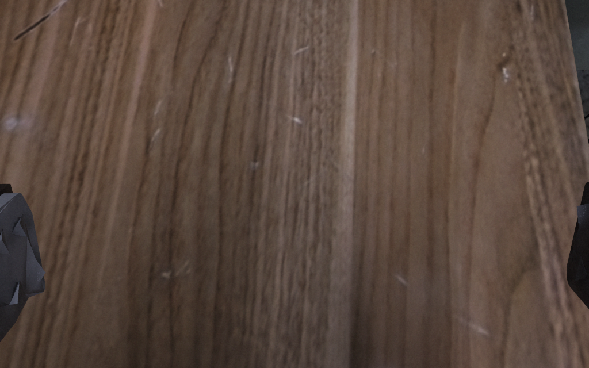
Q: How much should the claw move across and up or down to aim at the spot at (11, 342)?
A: Adjust 0.120 m to the left and 0.112 m down.
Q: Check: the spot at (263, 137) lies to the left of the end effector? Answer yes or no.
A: Yes.
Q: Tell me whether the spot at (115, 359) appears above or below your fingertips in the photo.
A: The spot at (115, 359) appears below the fingertips in the photo.
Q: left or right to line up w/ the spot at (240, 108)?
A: Going by the photo, left.
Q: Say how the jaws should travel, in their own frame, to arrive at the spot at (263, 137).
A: In the tool frame, the offset from the fingertips to the spot at (263, 137) is 0.020 m to the left, 0.045 m down and 0.180 m forward.
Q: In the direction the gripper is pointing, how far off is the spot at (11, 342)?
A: Roughly 0.112 m.
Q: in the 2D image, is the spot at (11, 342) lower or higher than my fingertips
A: In the 2D image, the spot at (11, 342) appears lower than the fingertips.
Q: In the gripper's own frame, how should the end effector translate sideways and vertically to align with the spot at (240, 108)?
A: The alignment correction needed for the spot at (240, 108) in the end effector's frame is 0.032 m to the left and 0.034 m down.
